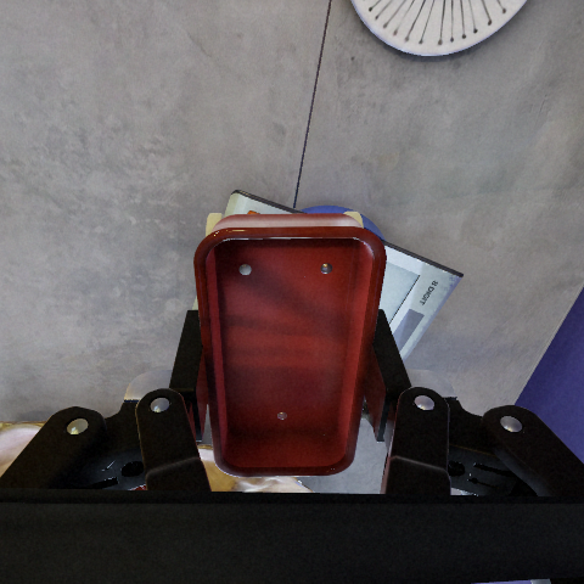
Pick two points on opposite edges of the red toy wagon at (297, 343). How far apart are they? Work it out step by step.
Physical span ≈ 4.9 cm
Endpoints: (203, 345), (372, 343)
Apparent span = √((372 − 203)² + (345 − 343)²) = 169 px
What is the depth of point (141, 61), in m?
0.249
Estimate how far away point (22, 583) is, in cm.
1.6
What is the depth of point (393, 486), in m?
0.088
